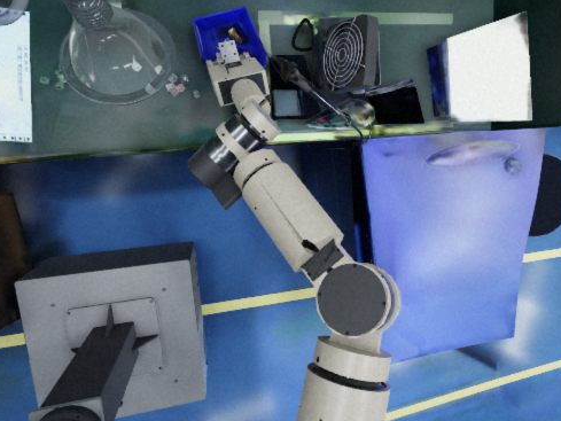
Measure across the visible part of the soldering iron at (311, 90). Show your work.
True span ≈ 15.5 cm
Edges: (290, 72), (349, 124)
Apparent span = √((349 - 290)² + (124 - 72)²) = 79 px
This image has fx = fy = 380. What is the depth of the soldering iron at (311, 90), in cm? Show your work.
Depth = focal length × true span / apparent span = 380 × 15.5 / 79 = 74.6 cm
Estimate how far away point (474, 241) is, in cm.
100.0
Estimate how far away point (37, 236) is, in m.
1.373
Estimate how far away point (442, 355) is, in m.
1.894
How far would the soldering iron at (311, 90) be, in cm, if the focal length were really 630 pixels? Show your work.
Depth = focal length × true span / apparent span = 630 × 15.5 / 79 = 123.6 cm
